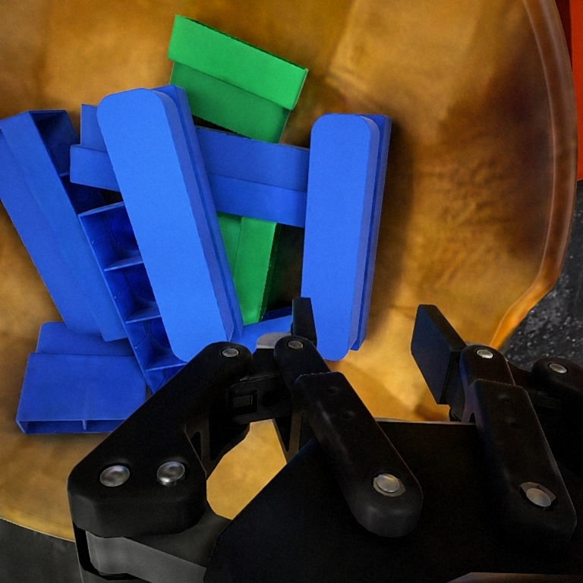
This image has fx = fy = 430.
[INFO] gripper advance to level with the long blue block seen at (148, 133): 3.2 cm
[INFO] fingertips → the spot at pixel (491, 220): 8.0 cm
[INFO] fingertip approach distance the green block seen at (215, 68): 7.0 cm
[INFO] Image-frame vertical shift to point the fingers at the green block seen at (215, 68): Up
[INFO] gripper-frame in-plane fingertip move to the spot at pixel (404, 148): 3.2 cm to the right and 6.0 cm up
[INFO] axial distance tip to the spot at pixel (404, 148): 8.1 cm
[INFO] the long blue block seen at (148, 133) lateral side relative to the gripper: Left
